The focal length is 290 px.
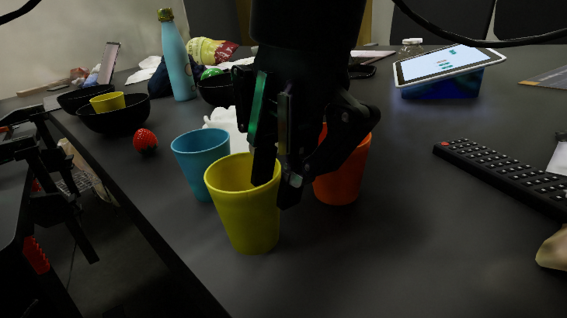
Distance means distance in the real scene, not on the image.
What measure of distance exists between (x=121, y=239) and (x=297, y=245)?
4.704 ft

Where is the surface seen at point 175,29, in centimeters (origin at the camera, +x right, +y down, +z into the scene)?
(-31.0, -36.9, 80.4)

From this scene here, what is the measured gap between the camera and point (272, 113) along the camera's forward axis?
23.3cm

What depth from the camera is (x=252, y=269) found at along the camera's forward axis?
29.2cm

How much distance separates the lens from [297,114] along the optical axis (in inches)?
8.14

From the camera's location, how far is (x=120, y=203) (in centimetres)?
45.0

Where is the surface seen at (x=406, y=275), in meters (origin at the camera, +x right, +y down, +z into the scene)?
(0.109, 0.106, 0.277)

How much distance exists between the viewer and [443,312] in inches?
9.66

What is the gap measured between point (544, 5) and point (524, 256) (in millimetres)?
1301

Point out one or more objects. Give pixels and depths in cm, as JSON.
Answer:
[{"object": "light blue bottle", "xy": [186, 77], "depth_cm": 85.0}, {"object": "tablet", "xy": [456, 63], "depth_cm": 67.1}, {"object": "black remote control", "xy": [544, 202], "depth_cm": 33.3}]

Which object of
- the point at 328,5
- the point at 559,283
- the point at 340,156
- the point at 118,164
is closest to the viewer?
the point at 328,5

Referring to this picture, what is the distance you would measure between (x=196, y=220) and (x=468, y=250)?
0.295 metres

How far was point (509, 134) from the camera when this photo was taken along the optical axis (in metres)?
0.500

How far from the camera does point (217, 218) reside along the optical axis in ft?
1.206

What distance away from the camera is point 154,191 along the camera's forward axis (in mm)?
435

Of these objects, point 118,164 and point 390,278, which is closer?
point 390,278

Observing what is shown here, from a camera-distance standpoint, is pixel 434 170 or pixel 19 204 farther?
pixel 434 170

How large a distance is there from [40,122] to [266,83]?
562mm
